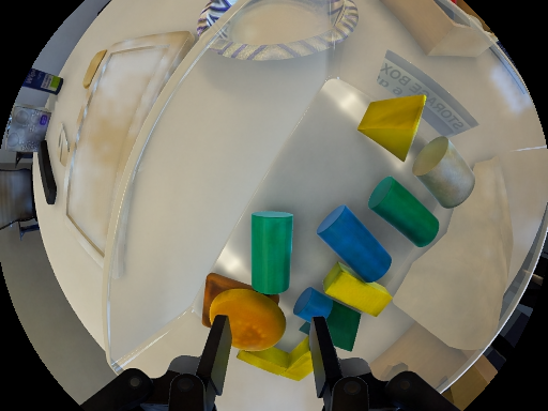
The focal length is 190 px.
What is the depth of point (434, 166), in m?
0.10
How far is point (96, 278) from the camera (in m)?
0.21
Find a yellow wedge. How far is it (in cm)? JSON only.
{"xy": [381, 116], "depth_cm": 11.8}
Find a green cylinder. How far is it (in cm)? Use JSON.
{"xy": [269, 261], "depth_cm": 13.0}
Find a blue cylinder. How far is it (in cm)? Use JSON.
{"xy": [336, 231], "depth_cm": 12.3}
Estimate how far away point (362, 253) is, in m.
0.12
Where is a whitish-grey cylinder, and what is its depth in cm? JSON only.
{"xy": [446, 168], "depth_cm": 9.6}
